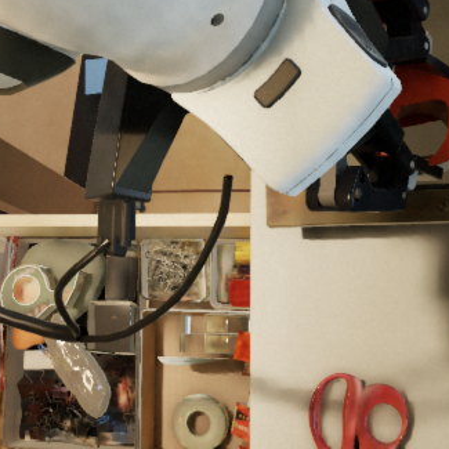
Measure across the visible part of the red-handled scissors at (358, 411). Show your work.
Actual span ~ 4.8 cm
Edges: (358, 378), (358, 439)
Span in pixels = 439 - 378 = 61 px
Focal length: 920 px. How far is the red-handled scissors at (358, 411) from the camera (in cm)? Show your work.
Distance from the camera = focal length * actual span / span in pixels = 920 * 4.8 / 61 = 72.4 cm
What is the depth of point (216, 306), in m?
0.96
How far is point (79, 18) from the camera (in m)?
0.32
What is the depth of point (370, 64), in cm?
34.1
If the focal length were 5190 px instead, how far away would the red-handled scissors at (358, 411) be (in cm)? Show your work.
Distance from the camera = focal length * actual span / span in pixels = 5190 * 4.8 / 61 = 408.4 cm
